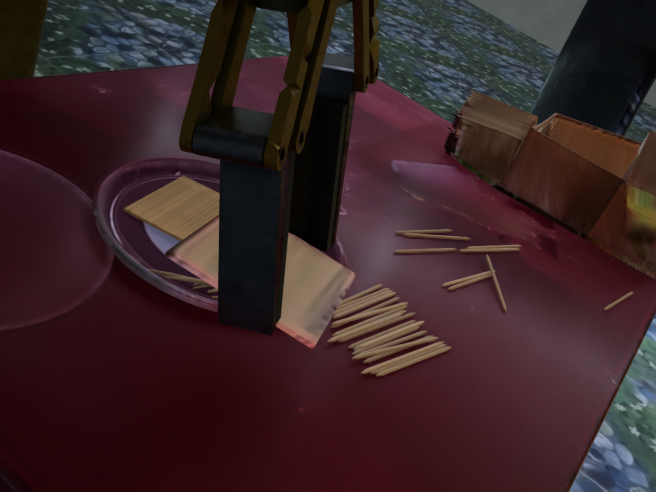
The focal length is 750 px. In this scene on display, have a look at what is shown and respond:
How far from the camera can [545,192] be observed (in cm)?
65.1

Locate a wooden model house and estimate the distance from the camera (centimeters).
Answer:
(567, 169), 63.7 centimeters

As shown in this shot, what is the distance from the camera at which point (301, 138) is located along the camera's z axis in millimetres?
241

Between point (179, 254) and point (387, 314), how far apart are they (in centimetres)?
16.9

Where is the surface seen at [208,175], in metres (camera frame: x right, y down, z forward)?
(-0.077, -0.045, 0.480)

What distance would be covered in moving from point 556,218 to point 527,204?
0.091 ft

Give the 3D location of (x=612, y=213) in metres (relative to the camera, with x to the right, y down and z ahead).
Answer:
(0.240, -0.027, 0.633)

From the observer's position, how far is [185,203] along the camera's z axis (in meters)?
0.437

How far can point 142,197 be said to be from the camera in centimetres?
43.1

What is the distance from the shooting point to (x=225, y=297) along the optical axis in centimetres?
27.3

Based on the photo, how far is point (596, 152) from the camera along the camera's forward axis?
2.411 feet

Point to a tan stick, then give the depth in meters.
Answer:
(367,371), 0.374 meters

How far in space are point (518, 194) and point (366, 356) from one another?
1.087 feet

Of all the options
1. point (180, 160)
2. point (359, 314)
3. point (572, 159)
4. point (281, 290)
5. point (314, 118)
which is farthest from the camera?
point (572, 159)

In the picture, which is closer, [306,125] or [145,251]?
[306,125]

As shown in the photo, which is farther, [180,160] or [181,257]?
[180,160]

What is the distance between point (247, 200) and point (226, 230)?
0.015 meters

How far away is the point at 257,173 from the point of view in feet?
0.805

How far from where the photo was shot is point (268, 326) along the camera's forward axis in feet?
0.897
